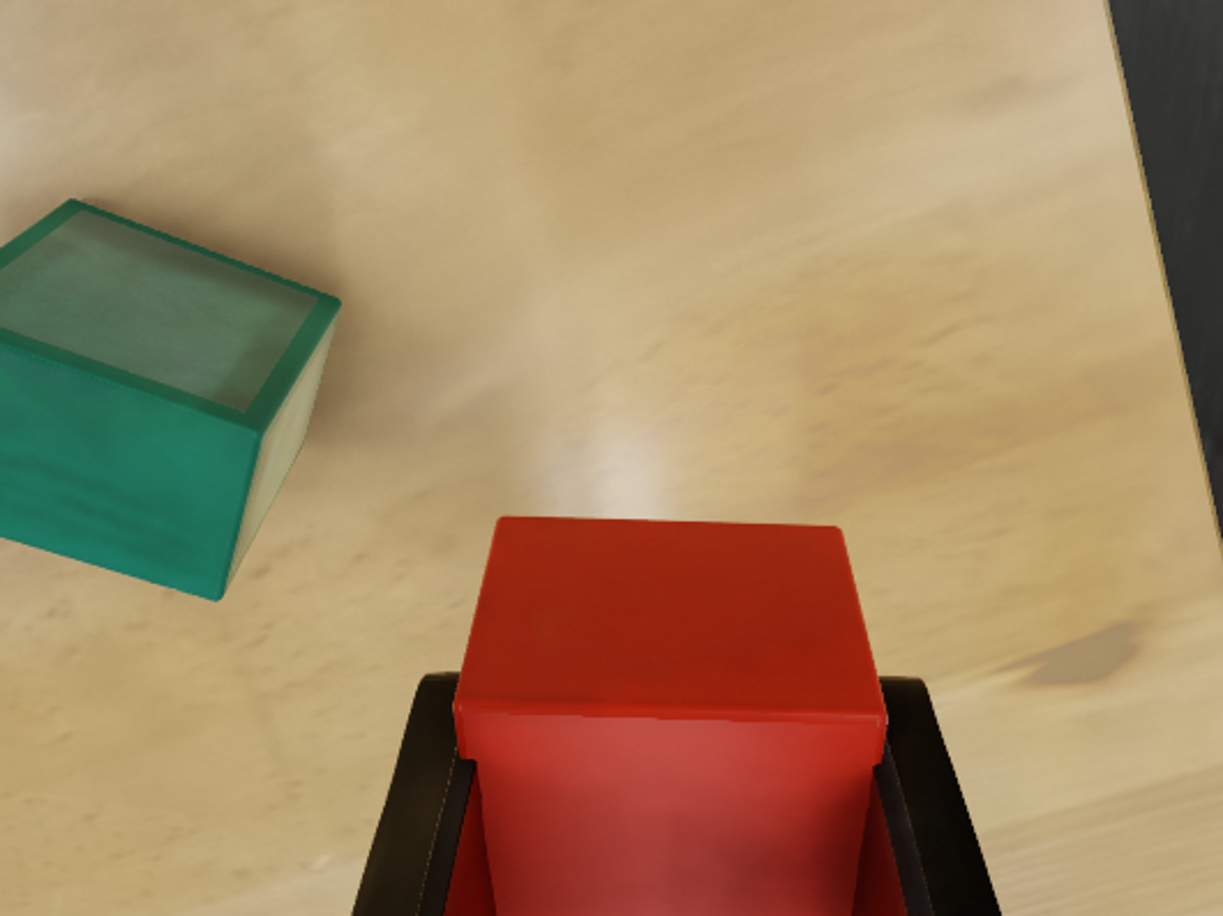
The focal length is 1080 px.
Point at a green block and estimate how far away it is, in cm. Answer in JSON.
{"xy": [171, 411], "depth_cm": 12.0}
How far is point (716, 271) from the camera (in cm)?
15.3
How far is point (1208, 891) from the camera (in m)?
0.222
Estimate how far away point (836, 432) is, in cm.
16.6
